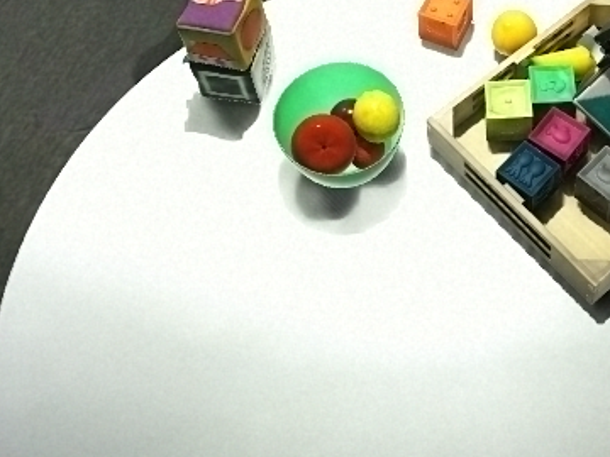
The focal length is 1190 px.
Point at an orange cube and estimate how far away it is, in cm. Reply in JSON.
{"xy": [446, 22], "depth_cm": 146.9}
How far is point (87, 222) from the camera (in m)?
1.38
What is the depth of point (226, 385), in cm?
127.4
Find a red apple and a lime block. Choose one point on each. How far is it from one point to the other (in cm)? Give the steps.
Red apple: pixel (310, 151), depth: about 132.9 cm
Lime block: pixel (512, 126), depth: about 140.9 cm
Offset across the image: about 22.9 cm
Depth offset = 140.9 - 132.9 = 8.0 cm
Total distance = sqrt(offset across the image^2 + depth offset^2) = sqrt(22.9^2 + 8.0^2) = 24.3 cm
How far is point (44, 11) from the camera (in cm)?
246.7
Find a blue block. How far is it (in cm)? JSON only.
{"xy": [532, 178], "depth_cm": 134.7}
